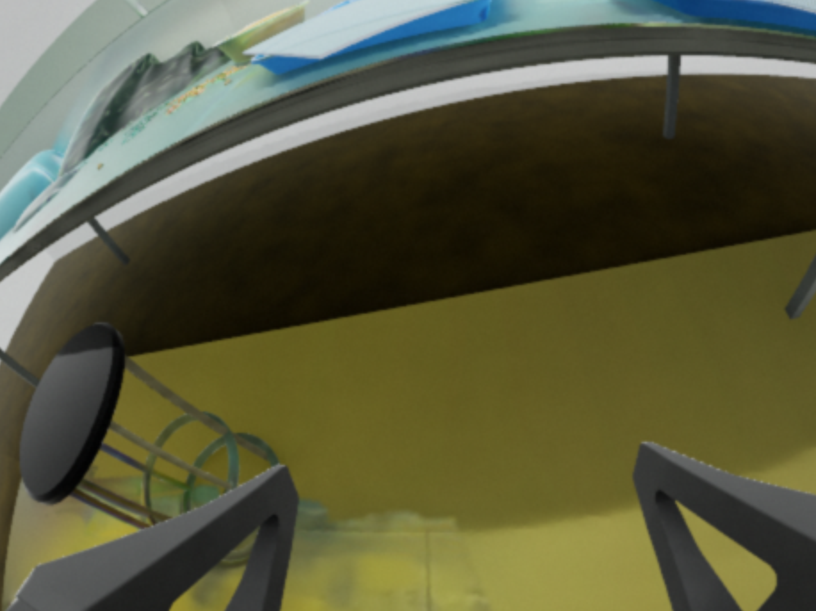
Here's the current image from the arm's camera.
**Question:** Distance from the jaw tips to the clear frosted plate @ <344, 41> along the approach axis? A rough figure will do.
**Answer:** 0.24 meters

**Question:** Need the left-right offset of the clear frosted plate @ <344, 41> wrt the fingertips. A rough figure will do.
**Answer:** left 0.09 meters

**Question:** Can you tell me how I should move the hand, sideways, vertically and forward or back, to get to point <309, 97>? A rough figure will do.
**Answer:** left 0.14 meters / up 0.16 meters / forward 0.30 meters

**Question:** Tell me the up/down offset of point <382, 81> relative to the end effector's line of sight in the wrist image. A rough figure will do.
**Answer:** up 0.17 meters

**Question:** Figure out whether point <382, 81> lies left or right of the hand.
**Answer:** left

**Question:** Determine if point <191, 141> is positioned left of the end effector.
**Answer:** yes

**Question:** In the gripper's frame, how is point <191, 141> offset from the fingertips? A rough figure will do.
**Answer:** left 0.29 meters / up 0.13 meters / forward 0.32 meters

